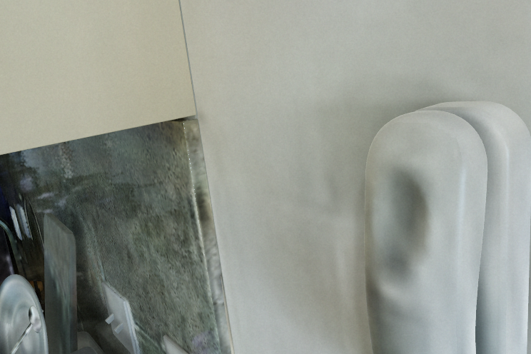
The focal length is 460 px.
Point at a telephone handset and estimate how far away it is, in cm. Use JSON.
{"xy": [438, 160], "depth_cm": 20.5}
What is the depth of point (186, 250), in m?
0.542
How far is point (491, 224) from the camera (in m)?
0.224
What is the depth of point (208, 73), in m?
0.442
